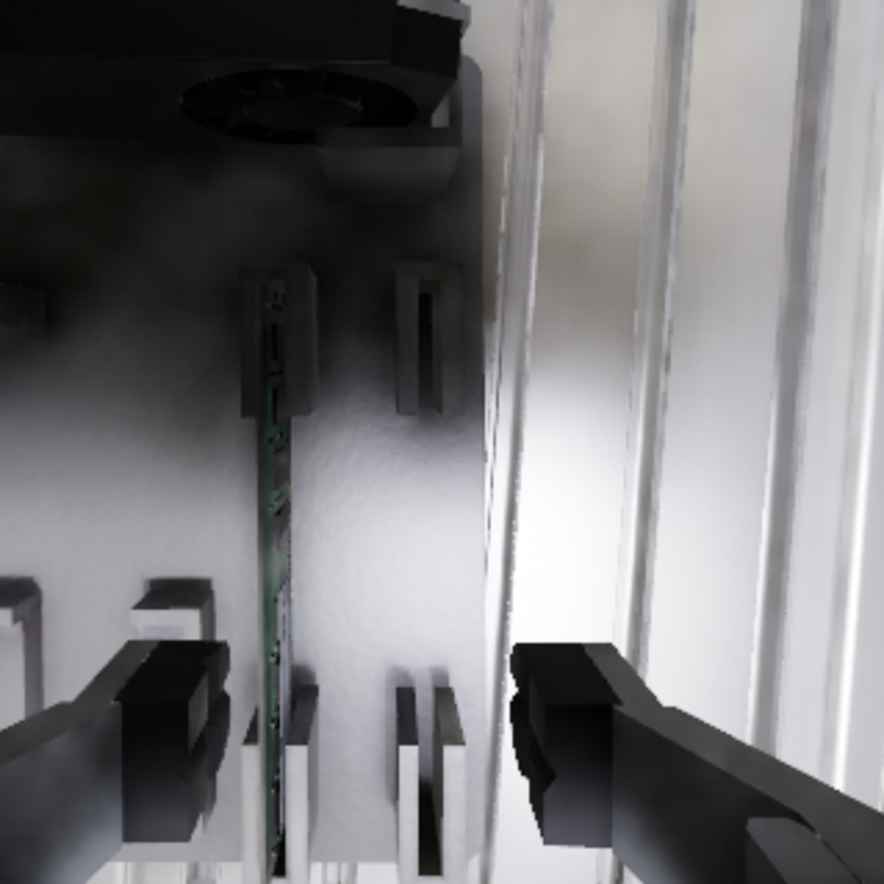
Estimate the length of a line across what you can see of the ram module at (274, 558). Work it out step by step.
Physical size ≈ 13.2 cm
Endpoints: (272, 288), (277, 858)
Apparent size = sqrt((277 - 272)^2 + (858 - 288)^2) = 570 px
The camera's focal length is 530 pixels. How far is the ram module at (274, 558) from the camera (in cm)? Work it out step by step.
Depth = focal length * physical size / apparent size = 530 * 13.2 / 570 = 12.3 cm
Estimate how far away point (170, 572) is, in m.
0.14
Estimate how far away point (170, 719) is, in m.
0.07
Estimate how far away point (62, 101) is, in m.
0.09
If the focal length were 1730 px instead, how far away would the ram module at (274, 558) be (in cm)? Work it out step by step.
Depth = focal length * physical size / apparent size = 1730 * 13.2 / 570 = 40.1 cm
